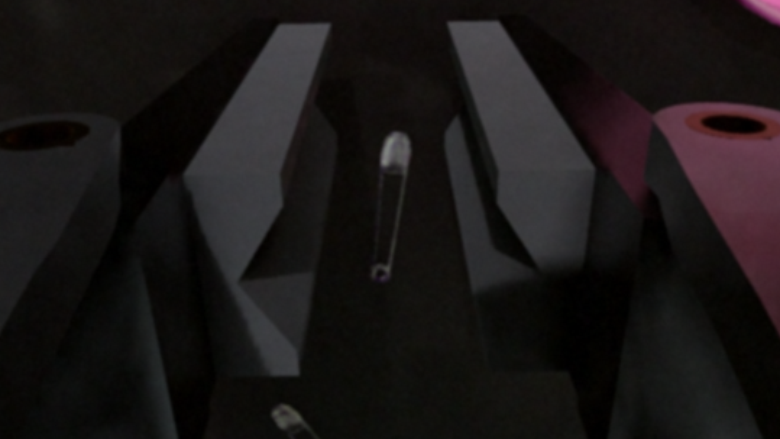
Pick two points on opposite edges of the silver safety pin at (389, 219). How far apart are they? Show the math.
Physical size ≈ 2.9 cm
Edges: (384, 281), (397, 131)
Size in the image = √((397 - 384)² + (281 - 131)²) = 151 px
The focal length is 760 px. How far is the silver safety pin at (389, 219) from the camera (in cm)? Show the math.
Depth = focal length × physical size / size in the image = 760 × 2.9 / 151 = 14.6 cm
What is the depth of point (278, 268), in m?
0.07
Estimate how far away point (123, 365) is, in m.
0.05
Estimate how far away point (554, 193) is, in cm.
6.0
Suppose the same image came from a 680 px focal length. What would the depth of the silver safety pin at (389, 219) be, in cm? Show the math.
Depth = focal length × physical size / size in the image = 680 × 2.9 / 151 = 13.1 cm
